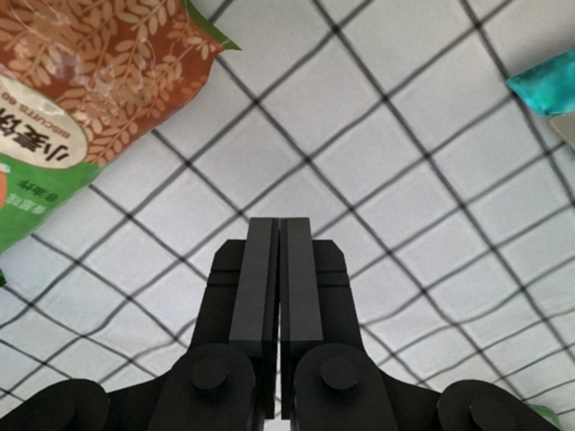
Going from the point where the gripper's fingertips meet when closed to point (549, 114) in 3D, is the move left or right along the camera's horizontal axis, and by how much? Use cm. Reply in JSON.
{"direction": "right", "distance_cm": 11.2}

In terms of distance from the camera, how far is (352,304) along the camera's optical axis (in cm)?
7.2

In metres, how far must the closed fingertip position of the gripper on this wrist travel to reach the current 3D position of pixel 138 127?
0.12

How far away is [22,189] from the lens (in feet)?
0.60

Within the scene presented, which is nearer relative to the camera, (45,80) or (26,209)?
(45,80)

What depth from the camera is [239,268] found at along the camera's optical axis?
0.08 m

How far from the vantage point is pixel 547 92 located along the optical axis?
0.539ft

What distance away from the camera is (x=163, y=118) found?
0.18m

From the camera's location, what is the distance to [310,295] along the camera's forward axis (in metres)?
0.07

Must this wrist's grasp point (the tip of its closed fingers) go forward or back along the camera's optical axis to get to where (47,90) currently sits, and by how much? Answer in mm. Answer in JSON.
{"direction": "forward", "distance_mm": 66}

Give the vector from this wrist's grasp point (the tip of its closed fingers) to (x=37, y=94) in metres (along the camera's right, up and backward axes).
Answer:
(-0.098, 0.060, -0.066)

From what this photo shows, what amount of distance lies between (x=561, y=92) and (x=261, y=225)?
0.498 ft

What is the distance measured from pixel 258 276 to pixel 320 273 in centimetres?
1.4

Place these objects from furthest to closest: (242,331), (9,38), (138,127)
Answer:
1. (138,127)
2. (9,38)
3. (242,331)

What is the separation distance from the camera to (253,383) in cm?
5.3

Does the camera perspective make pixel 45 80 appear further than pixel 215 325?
Yes

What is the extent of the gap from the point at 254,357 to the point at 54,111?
0.488 ft

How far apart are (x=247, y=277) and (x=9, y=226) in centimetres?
18.2

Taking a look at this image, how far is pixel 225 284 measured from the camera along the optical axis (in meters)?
0.08

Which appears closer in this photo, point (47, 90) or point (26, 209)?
point (47, 90)

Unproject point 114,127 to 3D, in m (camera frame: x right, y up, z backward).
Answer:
(-0.076, 0.039, -0.173)

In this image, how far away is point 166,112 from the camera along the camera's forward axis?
7.08 inches

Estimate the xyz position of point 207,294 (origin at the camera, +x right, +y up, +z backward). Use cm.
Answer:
(-1.5, -1.5, -7.4)

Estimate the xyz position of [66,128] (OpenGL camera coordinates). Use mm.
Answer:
(-94, 37, -167)

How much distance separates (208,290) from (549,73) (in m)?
0.17

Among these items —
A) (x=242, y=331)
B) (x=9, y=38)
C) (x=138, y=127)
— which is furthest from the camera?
(x=138, y=127)
